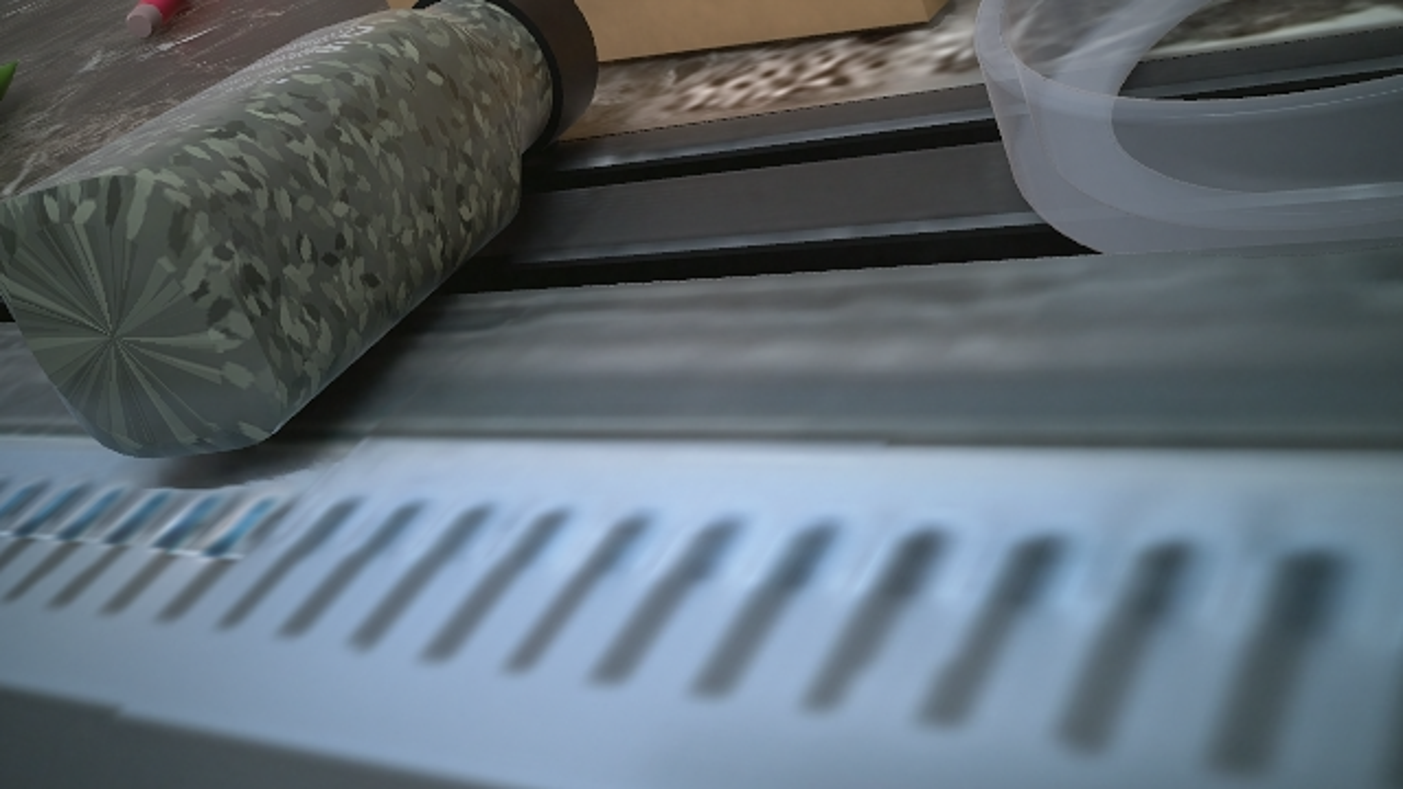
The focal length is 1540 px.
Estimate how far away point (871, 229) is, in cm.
19.9
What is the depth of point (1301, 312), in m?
0.142
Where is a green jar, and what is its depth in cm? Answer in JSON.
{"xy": [332, 196], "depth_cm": 19.7}
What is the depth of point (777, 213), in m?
0.213
